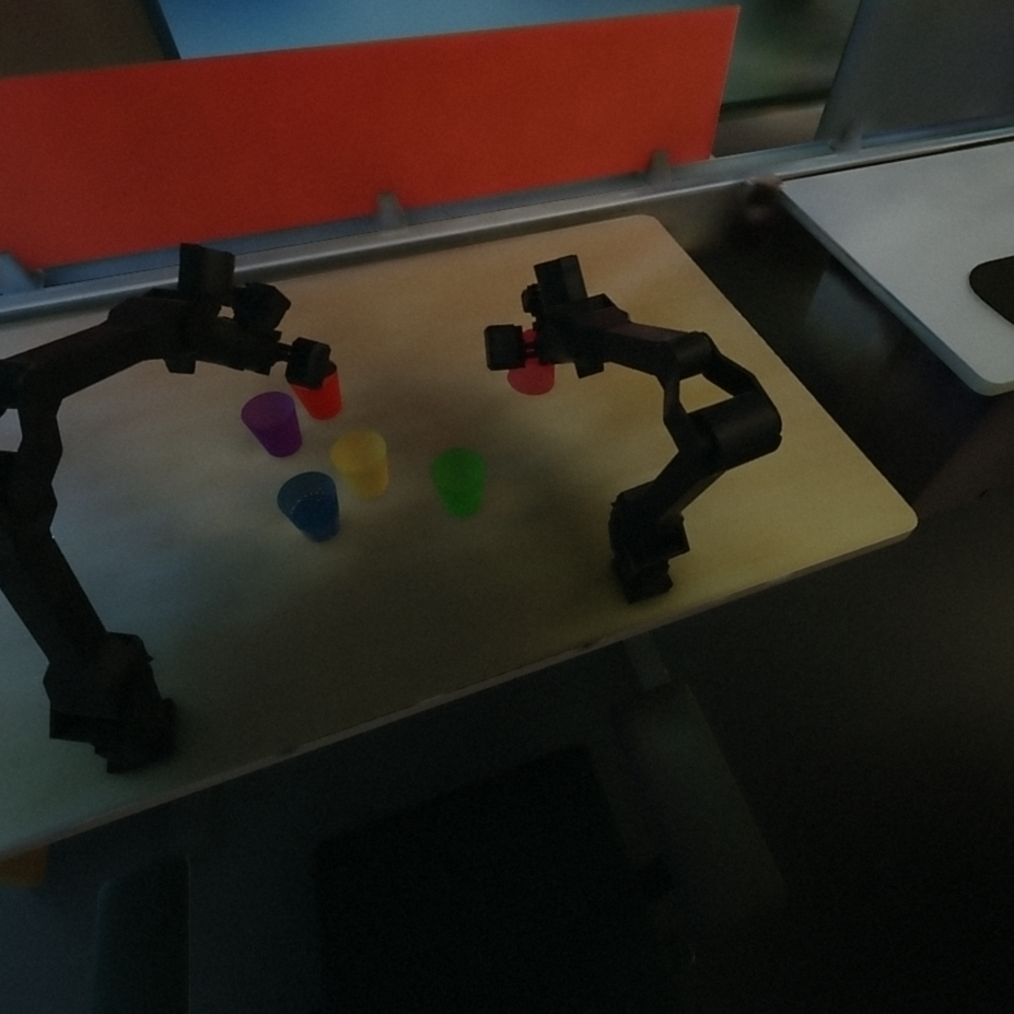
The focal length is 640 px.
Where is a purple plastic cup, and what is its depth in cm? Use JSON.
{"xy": [281, 433], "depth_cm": 94.5}
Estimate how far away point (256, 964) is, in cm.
117.3
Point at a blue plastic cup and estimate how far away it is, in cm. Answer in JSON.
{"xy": [304, 502], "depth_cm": 89.3}
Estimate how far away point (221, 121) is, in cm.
108.9
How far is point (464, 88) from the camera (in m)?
1.18
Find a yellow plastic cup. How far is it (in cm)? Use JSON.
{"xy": [349, 458], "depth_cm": 94.4}
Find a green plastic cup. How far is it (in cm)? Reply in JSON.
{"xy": [468, 469], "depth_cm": 93.5}
